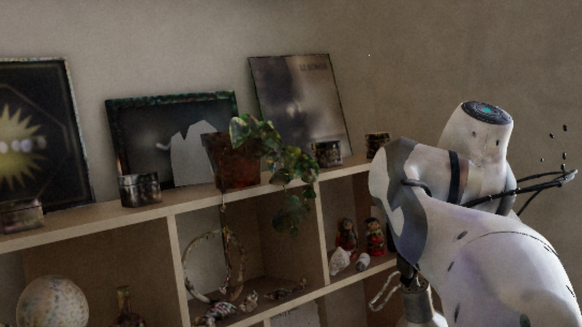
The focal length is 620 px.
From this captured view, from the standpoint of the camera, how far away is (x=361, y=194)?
1.878 m

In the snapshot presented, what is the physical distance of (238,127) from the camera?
1.233 metres

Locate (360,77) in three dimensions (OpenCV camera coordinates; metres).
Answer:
(0.224, -0.275, 1.980)

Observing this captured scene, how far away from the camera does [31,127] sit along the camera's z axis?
1252 mm

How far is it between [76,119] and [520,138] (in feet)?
3.692

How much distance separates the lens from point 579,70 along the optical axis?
151.6 centimetres

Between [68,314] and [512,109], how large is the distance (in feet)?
3.988

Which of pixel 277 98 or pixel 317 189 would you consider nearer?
pixel 317 189

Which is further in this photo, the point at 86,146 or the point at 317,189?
the point at 317,189

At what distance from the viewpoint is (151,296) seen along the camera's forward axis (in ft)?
4.231

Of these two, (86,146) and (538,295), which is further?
(86,146)

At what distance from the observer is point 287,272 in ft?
5.160

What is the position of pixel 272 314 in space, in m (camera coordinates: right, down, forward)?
(-0.040, 0.336, 1.361)

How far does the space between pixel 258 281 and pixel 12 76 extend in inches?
29.43

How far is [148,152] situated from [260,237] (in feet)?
1.259

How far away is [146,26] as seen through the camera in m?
1.468

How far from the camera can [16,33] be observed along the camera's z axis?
4.178ft
